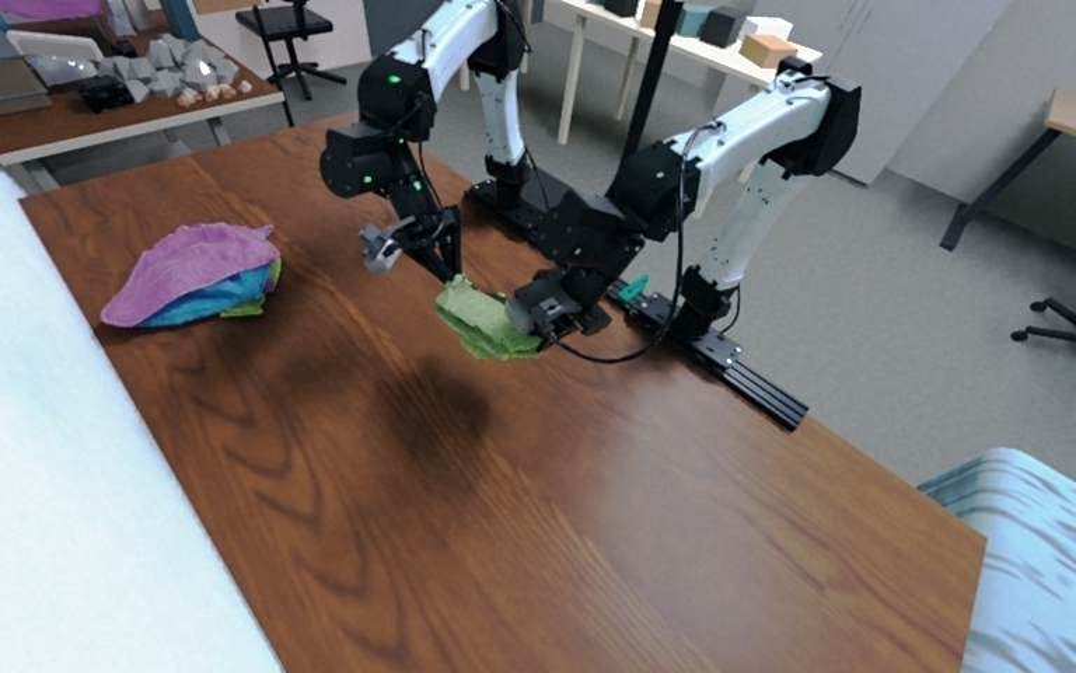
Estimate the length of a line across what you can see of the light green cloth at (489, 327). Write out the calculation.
Real size ≈ 14.2 cm
Opposite edges: (451, 281), (514, 357)
Size in pixels = √((514 − 451)² + (357 − 281)²) = 99 px
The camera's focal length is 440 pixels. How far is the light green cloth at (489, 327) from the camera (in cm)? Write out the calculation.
Depth = focal length × real size / size in pixels = 440 × 14.2 / 99 = 63.1 cm
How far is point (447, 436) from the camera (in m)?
0.68
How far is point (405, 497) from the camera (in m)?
0.61
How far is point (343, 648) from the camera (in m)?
0.50
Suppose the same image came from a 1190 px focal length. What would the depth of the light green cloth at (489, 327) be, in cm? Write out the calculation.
Depth = focal length × real size / size in pixels = 1190 × 14.2 / 99 = 170.7 cm
